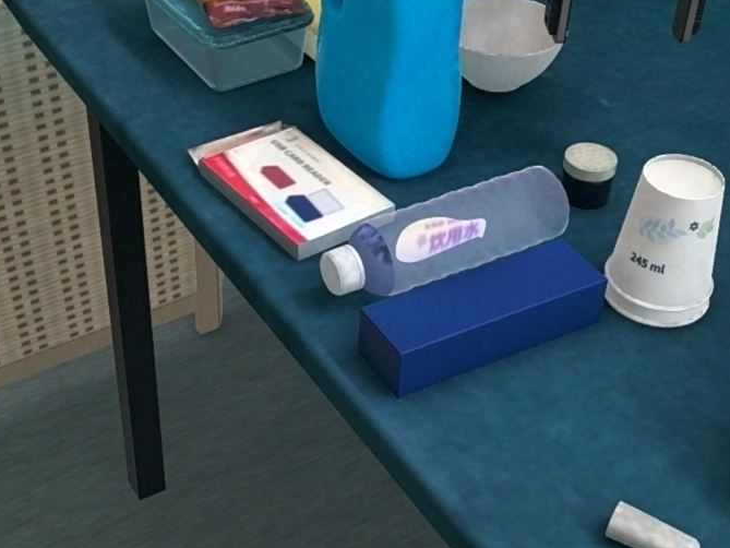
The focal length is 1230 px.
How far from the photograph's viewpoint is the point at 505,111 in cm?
106.0

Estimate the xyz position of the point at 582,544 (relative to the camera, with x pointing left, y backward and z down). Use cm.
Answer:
(-12.2, -69.5, 15.2)

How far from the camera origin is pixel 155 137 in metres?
1.01

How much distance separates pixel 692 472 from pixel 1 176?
1.09m

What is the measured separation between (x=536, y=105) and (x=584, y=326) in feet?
0.97

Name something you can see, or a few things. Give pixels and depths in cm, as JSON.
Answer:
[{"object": "blue detergent bottle", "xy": [368, 21], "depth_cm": 90.8}, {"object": "nested paper cup", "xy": [656, 274], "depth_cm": 82.5}, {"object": "dark blue box", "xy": [397, 332], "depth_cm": 77.0}, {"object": "clear rectangular container", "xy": [228, 71], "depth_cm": 104.9}, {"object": "clear plastic bottle", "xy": [463, 243], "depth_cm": 84.5}]

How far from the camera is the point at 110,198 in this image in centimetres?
136.8

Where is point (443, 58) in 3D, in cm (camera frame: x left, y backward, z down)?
(-5.8, -91.5, -16.0)

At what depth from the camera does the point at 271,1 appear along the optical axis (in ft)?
3.46

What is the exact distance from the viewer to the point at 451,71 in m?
0.92

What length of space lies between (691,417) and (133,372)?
2.974ft

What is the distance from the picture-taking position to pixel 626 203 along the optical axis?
960mm

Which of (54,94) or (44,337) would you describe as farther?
(44,337)

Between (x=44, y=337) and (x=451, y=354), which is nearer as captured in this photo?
(x=451, y=354)

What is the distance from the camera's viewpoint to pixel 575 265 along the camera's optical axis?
831 millimetres

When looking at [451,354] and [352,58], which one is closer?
[451,354]

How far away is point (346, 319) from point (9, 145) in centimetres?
86.7

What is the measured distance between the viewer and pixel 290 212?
90.5cm
